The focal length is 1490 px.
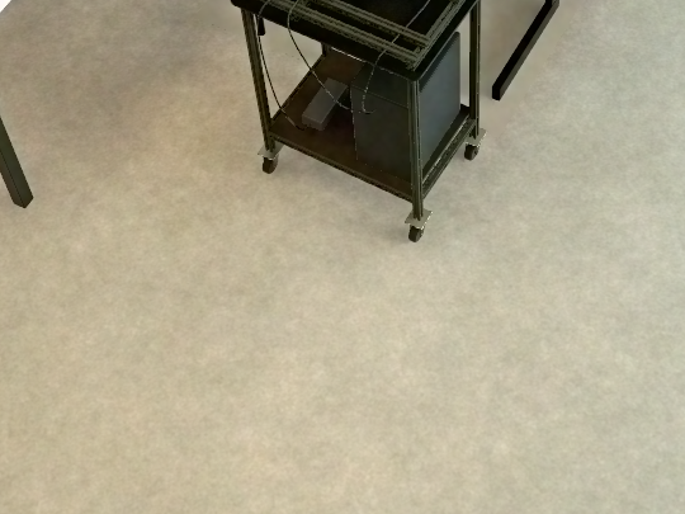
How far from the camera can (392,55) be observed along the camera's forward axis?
3211 millimetres

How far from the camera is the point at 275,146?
152.03 inches

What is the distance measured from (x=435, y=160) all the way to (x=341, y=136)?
248mm

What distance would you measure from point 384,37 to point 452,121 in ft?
1.694

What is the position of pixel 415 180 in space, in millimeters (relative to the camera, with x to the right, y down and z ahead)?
(175, -183, 3580)

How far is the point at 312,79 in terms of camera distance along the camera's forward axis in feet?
12.634

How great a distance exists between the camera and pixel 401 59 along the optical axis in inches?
126.13

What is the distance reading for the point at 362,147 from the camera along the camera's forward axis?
3.636 m

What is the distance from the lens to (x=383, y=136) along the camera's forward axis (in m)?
3.545

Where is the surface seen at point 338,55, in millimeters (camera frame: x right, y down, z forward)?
(-12, -529, 3889)

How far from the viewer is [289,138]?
375.1 cm

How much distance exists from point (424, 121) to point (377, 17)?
363 millimetres

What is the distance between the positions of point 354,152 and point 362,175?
0.067 meters

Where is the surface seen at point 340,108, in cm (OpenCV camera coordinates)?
(-0.5, -37.9, 379.3)

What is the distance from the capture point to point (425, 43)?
10.522 feet

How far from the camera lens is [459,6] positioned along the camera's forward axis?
330.0cm
